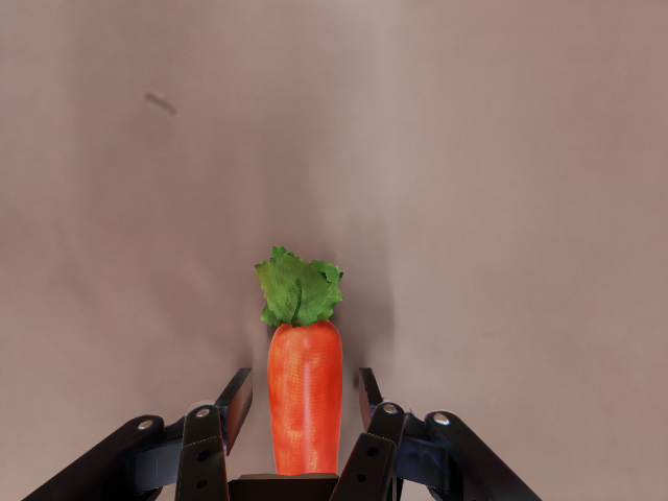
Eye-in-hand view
Please tell me the depth of the orange carrot at [294, 378] as seen from the camera. Measure in cm.
~12.0 cm
Distance of point [544, 30] from the lens (cm)?
~15.4 cm
What is the depth value of point [633, 215] (cm)?
~15.7 cm
What depth would a depth sensor at the camera report for point [572, 325] (cm)?
~15.7 cm
